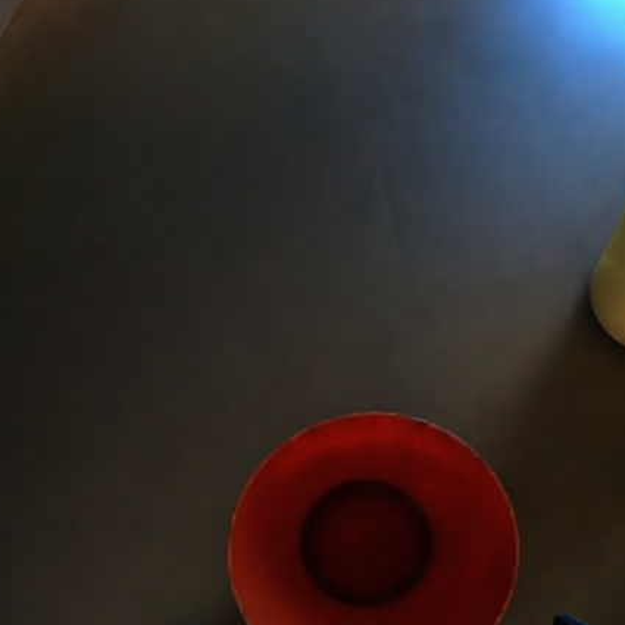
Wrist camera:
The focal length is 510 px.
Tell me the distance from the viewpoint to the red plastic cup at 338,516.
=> The red plastic cup at 338,516 sits 8.1 in from the camera.
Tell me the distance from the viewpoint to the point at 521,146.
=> The point at 521,146 sits 11.0 in from the camera.
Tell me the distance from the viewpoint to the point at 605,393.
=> The point at 605,393 sits 8.5 in from the camera.
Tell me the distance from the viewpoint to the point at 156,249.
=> The point at 156,249 sits 10.5 in from the camera.
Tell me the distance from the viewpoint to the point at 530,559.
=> The point at 530,559 sits 7.5 in from the camera.
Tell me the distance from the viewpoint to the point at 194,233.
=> The point at 194,233 sits 10.6 in from the camera.
